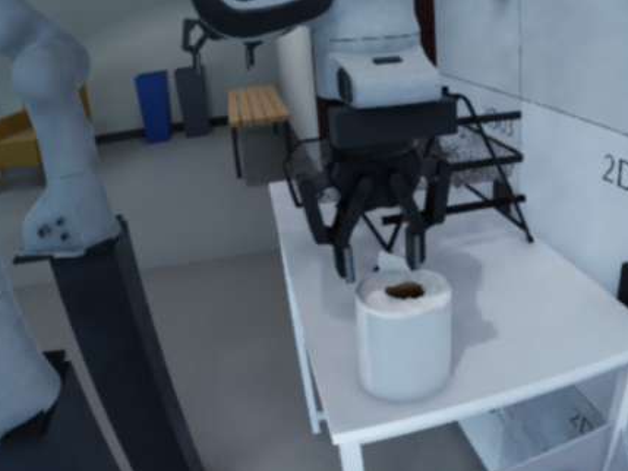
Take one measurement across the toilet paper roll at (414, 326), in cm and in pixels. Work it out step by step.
Actual span ≈ 9.1 cm
Edges: (357, 326), (450, 326)
Span in the image = 450 - 357 = 93 px
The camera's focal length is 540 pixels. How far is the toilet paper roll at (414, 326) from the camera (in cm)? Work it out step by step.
Distance = focal length * actual span / span in the image = 540 * 9.1 / 93 = 52.8 cm
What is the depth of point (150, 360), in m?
1.008
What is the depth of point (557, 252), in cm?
82.9
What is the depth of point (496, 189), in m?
0.990
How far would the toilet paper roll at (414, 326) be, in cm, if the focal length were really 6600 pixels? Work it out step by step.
Distance = focal length * actual span / span in the image = 6600 * 9.1 / 93 = 645.8 cm
